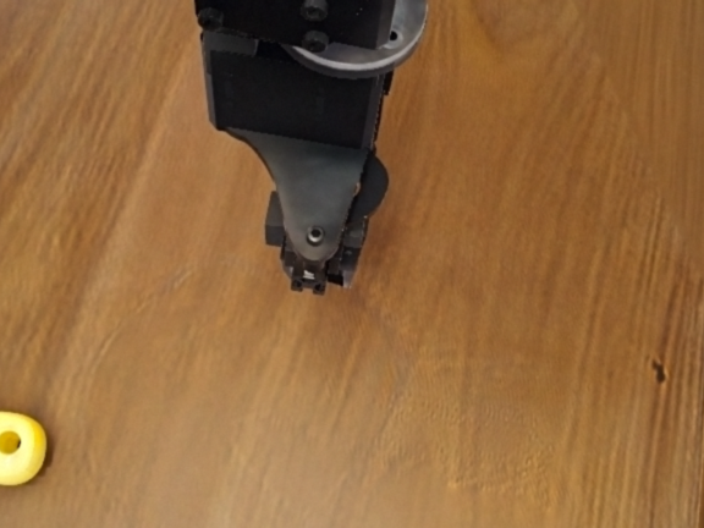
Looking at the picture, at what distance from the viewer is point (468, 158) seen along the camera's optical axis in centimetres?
41.2

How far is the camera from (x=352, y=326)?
0.377 m

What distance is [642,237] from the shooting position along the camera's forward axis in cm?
39.7

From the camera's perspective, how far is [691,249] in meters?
0.395

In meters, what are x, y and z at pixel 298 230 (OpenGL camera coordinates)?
(-0.014, 0.009, -0.249)

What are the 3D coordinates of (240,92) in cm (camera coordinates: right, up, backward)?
(-3.0, 4.6, -24.4)

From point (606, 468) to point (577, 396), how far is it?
30 mm

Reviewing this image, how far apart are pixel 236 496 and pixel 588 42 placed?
26.9 cm

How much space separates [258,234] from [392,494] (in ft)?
0.406

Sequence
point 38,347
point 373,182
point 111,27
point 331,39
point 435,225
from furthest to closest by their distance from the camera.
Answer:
point 111,27 → point 435,225 → point 38,347 → point 373,182 → point 331,39

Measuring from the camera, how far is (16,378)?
365 millimetres

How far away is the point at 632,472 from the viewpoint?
354mm

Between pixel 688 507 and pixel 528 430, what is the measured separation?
0.067 m

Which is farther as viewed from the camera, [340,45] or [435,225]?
[435,225]

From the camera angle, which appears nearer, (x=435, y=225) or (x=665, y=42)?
(x=435, y=225)

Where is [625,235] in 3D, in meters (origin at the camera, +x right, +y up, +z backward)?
(0.120, 0.013, -0.397)

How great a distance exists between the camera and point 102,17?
0.440 m

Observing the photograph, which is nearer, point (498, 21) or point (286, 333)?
point (286, 333)

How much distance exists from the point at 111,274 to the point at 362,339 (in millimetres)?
108

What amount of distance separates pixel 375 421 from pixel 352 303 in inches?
2.00

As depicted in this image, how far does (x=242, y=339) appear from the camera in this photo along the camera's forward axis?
374mm

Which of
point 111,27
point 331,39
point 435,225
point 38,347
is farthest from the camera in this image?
point 111,27

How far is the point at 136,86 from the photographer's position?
0.424 meters
